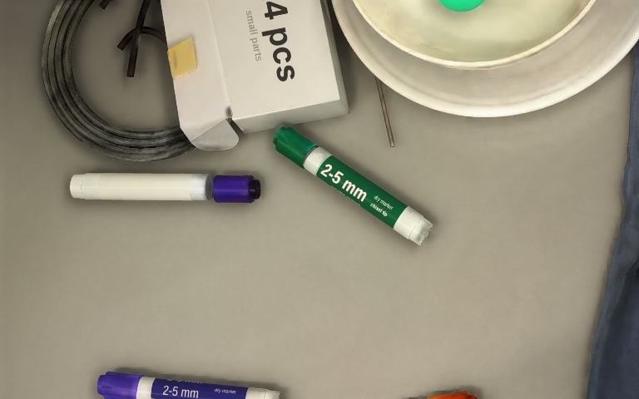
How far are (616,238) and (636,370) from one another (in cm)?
8.4

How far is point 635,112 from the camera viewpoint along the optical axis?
3.524ft

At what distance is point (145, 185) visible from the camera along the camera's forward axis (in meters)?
1.12

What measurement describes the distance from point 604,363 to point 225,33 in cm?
33.3

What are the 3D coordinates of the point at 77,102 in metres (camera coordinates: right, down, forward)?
(-0.168, -0.067, 1.157)

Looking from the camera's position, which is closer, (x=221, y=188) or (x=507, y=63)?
(x=507, y=63)

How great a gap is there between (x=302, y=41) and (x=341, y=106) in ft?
0.17

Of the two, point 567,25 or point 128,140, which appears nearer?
point 567,25

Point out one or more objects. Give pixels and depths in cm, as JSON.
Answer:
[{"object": "green marker", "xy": [406, 214], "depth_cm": 107.7}, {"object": "coiled black cable", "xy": [56, 67], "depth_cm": 116.8}, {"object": "thin rod", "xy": [388, 131], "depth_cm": 111.0}, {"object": "white marker", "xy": [109, 186], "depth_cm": 112.7}]

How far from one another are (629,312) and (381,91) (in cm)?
22.2

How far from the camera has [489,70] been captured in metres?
1.11

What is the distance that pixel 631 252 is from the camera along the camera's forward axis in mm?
1042

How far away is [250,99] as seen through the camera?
1.10m

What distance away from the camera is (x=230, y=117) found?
3.627ft

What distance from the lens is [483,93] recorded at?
3.565ft

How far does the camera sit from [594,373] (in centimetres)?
103.0

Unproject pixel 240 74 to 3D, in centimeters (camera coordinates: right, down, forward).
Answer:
(-5.3, -8.3, 111.1)
